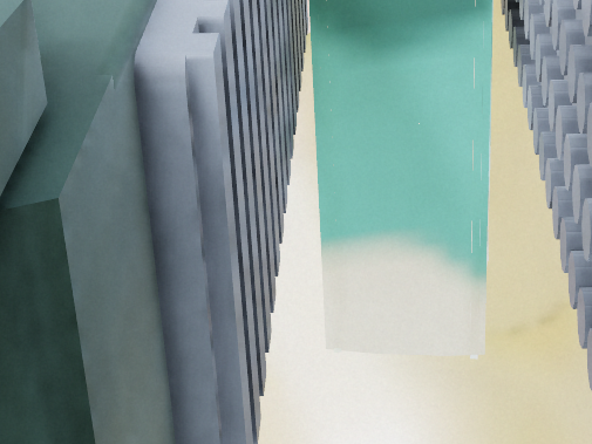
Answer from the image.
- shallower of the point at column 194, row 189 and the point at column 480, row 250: The point at column 194, row 189.
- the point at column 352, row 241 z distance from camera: 10.5 centimetres.
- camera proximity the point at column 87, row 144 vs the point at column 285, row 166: The point at column 87, row 144.
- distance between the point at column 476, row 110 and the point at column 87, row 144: 5.7 centimetres.
